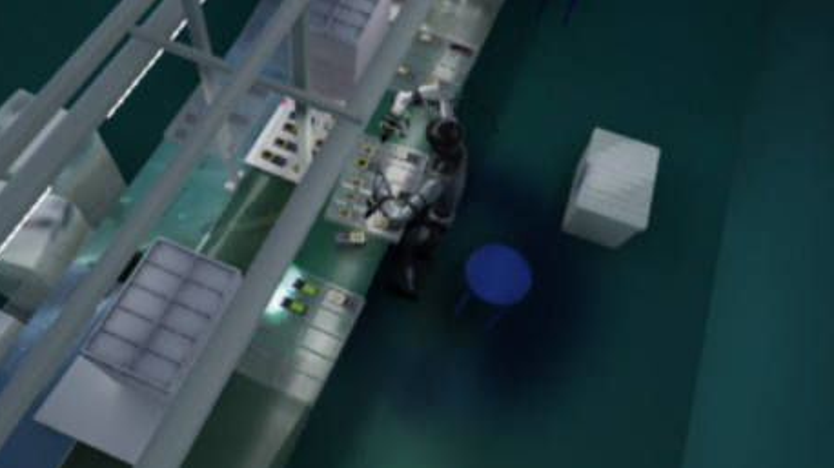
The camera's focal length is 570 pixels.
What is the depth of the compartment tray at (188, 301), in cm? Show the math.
True size ≈ 48.7 cm
Edge pixels: (124, 375), (196, 251)
Size in the image = √((196 - 124)² + (375 - 251)²) = 143 px
Depth = focal length × true size / size in the image = 570 × 48.7 / 143 = 194.1 cm
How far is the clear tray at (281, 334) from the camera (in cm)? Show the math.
True size ≈ 48.9 cm
Edge pixels: (273, 388), (326, 282)
Size in the image = √((326 - 273)² + (388 - 282)²) = 119 px
Depth = focal length × true size / size in the image = 570 × 48.9 / 119 = 234.2 cm
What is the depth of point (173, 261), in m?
2.01
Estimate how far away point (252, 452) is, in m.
2.07
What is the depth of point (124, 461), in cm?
202.6
